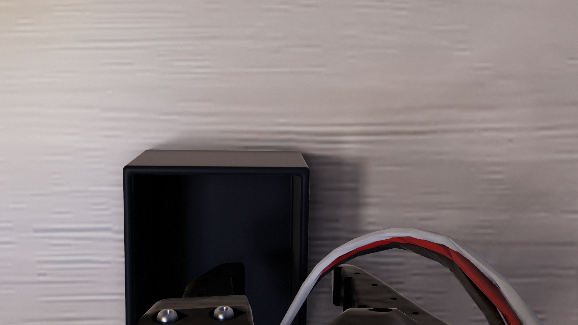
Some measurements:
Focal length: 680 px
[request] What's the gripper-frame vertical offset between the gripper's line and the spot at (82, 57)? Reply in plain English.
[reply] Seen from the wrist camera, the spot at (82, 57) sits off the gripper axis vertically, at 6.0 cm up.
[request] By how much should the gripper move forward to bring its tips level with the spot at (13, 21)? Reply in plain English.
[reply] The fingertips would draw level with the spot at (13, 21) after a forward move of 3.0 cm.
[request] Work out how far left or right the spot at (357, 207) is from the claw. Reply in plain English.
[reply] The left-right offset of the spot at (357, 207) with respect to the end effector is 2.6 cm to the right.
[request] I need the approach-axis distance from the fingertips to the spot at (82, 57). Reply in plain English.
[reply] The approach depth from the fingertips to the spot at (82, 57) is about 2.9 cm.
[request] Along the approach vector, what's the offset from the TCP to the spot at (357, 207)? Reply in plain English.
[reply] To be level with the spot at (357, 207), the gripper must still advance 2.9 cm.
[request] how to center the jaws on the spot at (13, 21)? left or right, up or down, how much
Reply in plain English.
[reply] The alignment correction needed for the spot at (13, 21) in the gripper's own frame is 8.2 cm to the left and 7.1 cm up.
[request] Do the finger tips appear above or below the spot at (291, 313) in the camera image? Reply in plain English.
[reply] The finger tips appear above the spot at (291, 313) in the camera image.
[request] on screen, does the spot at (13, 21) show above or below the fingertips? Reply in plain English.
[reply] The spot at (13, 21) appears above the fingertips in the image.
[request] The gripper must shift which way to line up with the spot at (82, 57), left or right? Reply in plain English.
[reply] From the hand's current position, the spot at (82, 57) is to the left.
